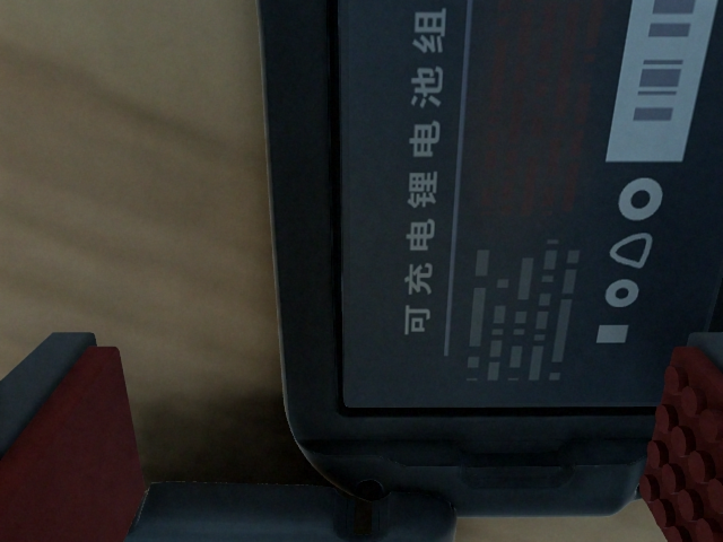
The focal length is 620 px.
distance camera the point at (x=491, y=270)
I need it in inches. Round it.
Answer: Somewhere near 3 inches.
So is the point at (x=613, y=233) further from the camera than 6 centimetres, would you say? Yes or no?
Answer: yes
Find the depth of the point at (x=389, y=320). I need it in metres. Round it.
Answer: The depth is 0.09 metres.
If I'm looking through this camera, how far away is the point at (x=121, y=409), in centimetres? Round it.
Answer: 7 centimetres or so.
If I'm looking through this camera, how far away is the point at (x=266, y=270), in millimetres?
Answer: 104 millimetres, roughly.
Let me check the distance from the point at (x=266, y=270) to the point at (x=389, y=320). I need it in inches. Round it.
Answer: Roughly 1 inch.
